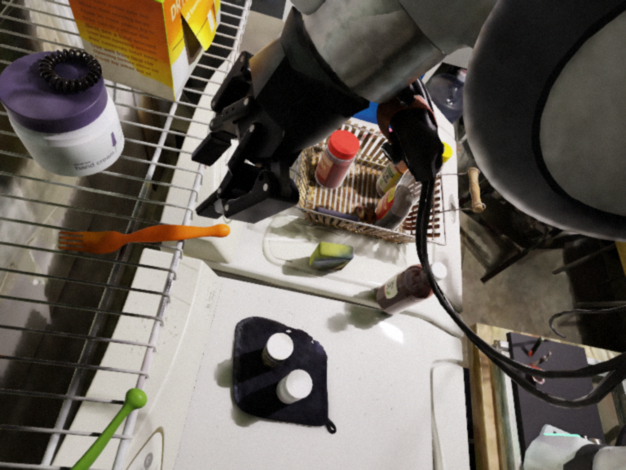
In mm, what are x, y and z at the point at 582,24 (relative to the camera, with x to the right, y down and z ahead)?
(68, -54, 96)

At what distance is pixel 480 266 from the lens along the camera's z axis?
205.8cm

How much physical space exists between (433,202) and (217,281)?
0.482 metres

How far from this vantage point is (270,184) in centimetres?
25.2

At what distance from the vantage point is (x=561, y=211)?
12.6 centimetres

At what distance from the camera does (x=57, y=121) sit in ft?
1.115

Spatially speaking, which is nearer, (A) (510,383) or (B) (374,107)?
(A) (510,383)

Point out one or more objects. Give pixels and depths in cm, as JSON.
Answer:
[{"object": "white jar", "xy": [91, 157], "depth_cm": 38.9}, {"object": "basket", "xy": [306, 160], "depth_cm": 82.8}, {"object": "coiled hair tie", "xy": [53, 64], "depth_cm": 35.3}]

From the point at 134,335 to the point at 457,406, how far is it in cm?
63.8

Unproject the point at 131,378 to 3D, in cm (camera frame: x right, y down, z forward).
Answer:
(-25.5, 20.1, 53.2)

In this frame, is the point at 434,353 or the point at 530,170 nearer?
the point at 530,170

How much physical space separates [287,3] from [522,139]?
3.822 feet

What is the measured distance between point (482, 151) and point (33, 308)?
922mm

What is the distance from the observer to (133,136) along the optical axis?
120.3 cm

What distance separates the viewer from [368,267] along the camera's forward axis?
797 mm

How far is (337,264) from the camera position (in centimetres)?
74.1

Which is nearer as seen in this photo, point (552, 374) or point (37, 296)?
point (552, 374)

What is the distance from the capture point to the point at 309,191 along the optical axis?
85.0 cm
